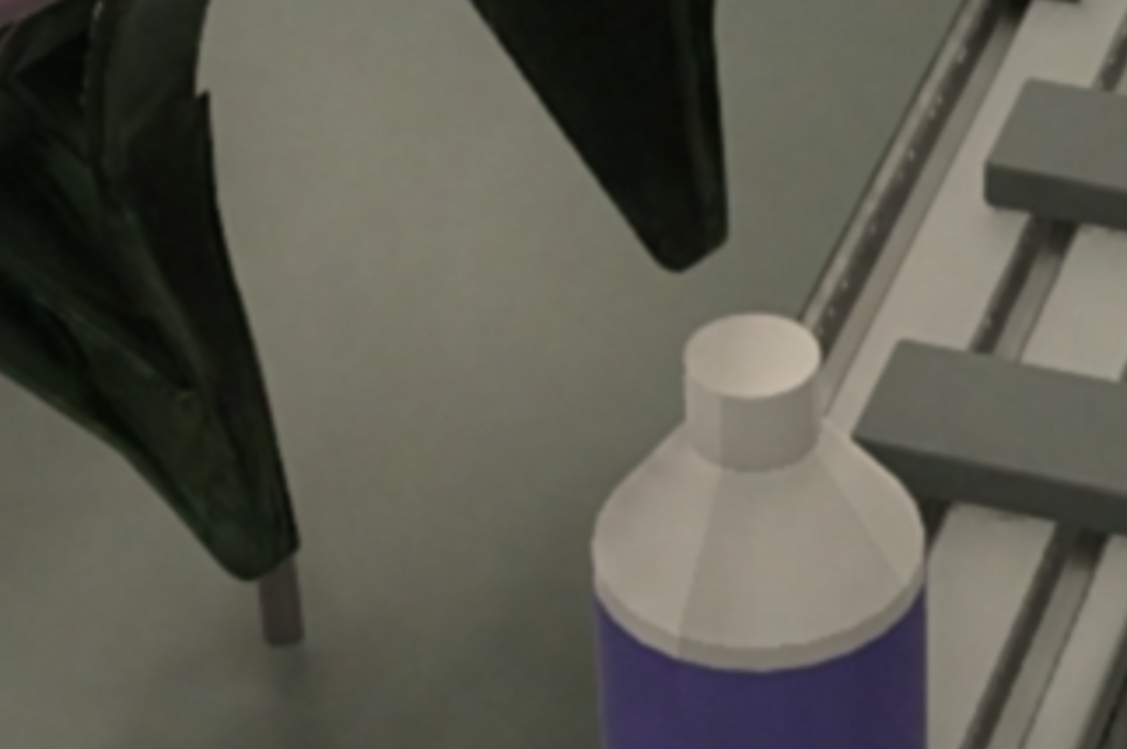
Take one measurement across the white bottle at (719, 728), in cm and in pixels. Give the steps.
True size ≈ 4.9 cm
Opposite edges: (602, 728), (926, 728)
Size in the image = 926 - 602 = 324 px
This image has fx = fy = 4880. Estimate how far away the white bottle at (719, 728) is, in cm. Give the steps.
Depth = focal length × true size / size in the image = 4880 × 4.9 / 324 = 73.8 cm
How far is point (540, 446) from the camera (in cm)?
91.3
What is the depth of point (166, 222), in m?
0.686
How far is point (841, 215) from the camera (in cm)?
96.7
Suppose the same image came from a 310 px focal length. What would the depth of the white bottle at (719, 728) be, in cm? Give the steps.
Depth = focal length × true size / size in the image = 310 × 4.9 / 324 = 4.7 cm
